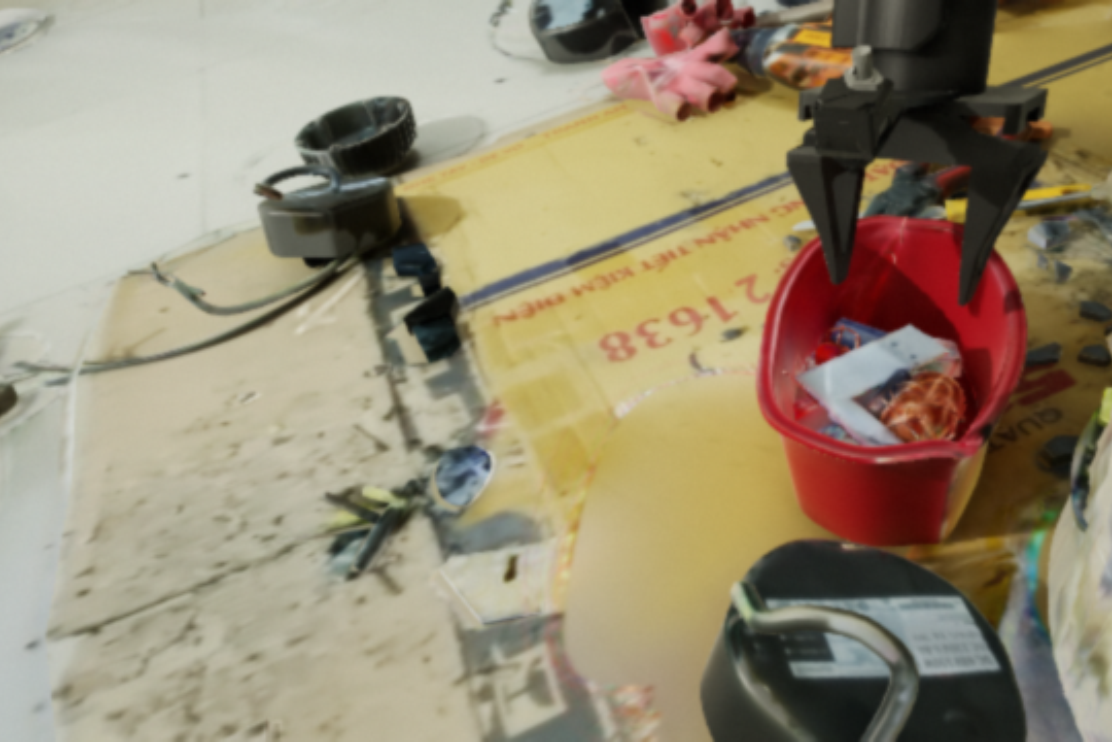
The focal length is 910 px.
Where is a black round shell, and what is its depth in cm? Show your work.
Location: (375, 145)
Endpoints: (300, 154), (415, 125)
Apparent span = √((415 − 300)² + (154 − 125)²) = 119 px
Real span ≈ 12.2 cm
Depth = focal length × real span ÷ apparent span = 910 × 12.2 ÷ 119 = 93.3 cm
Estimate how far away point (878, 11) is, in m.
0.403
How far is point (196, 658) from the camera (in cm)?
52.0
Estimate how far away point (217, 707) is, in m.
0.490
